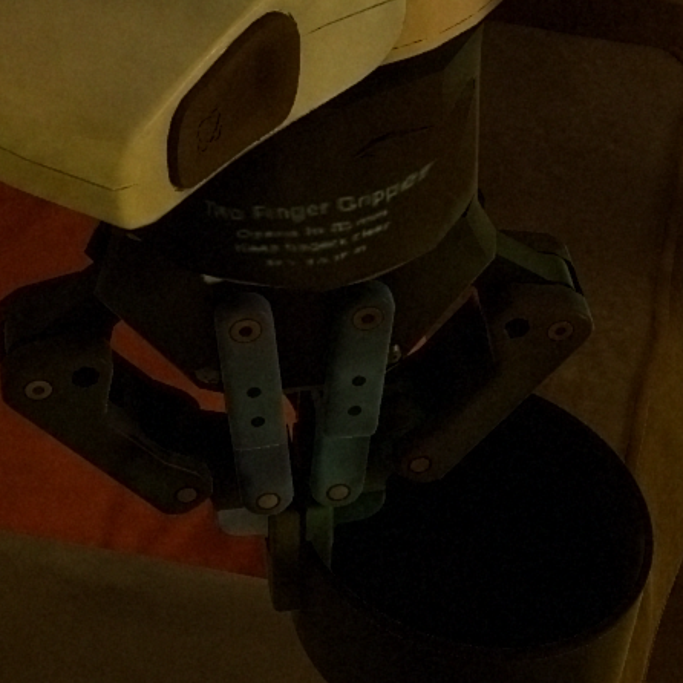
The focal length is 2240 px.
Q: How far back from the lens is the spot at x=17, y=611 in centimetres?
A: About 69.4 centimeters from the camera.
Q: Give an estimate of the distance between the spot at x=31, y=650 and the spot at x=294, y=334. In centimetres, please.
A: roughly 24.1 centimeters
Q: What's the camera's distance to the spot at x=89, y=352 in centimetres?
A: Roughly 46.2 centimeters from the viewpoint.
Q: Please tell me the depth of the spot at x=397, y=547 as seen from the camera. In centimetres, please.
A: Estimated at 57.1 centimeters.
